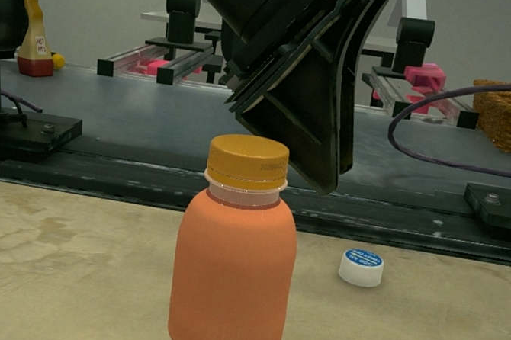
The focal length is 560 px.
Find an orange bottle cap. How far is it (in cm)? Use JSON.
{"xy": [241, 162], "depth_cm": 26.2}
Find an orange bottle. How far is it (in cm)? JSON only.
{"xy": [205, 318], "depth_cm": 28.2}
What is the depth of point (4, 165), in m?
0.542
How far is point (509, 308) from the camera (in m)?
0.393
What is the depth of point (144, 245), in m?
0.418
